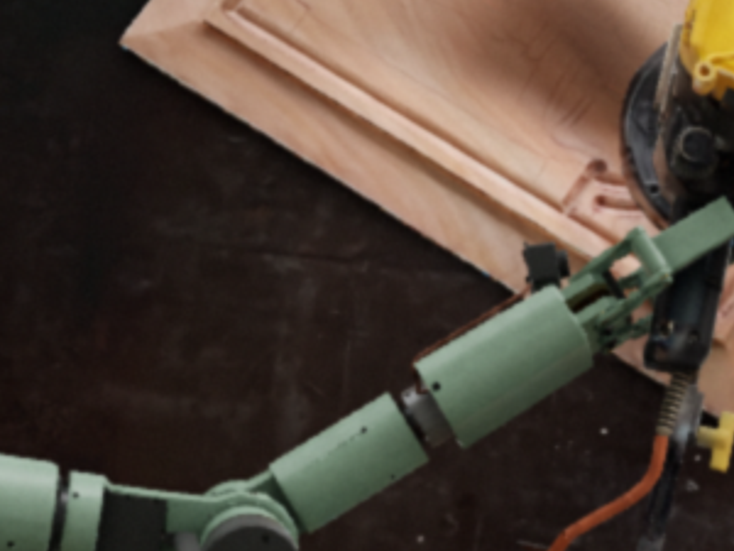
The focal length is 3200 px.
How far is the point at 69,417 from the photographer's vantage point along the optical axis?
210.6 centimetres

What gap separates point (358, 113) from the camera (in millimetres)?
2124

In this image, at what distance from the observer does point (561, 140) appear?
82.80 inches

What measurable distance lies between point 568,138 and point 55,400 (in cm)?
37.8

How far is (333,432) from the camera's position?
6.123ft

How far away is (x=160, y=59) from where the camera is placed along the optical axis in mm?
2166

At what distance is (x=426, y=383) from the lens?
1.83 m

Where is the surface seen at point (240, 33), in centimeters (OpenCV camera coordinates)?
(-8.5, -16.3, 215.3)

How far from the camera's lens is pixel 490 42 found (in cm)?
212.8

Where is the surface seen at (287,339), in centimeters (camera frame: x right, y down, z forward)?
(-5.2, 4.2, 210.6)

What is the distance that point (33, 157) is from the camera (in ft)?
7.10

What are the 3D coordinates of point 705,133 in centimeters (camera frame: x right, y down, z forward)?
(19.6, -8.2, 185.0)

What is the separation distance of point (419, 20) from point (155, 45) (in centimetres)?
18.1

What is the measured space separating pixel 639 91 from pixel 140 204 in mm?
359

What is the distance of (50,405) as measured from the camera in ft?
6.92

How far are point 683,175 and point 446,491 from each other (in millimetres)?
308
